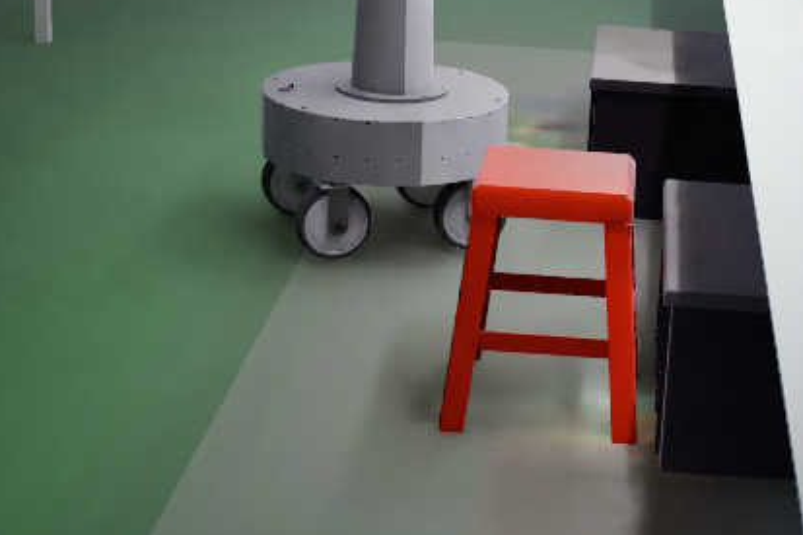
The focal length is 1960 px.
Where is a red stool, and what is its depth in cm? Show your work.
Pixel: (500, 174)
Opposite edges: (461, 287), (635, 299)
Size in the image = √((635 − 461)² + (299 − 287)²) = 174 px
True size ≈ 30.1 cm
Depth = focal length × true size / size in the image = 1960 × 30.1 / 174 = 339.1 cm
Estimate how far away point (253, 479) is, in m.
3.203
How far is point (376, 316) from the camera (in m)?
3.944
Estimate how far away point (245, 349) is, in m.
3.733
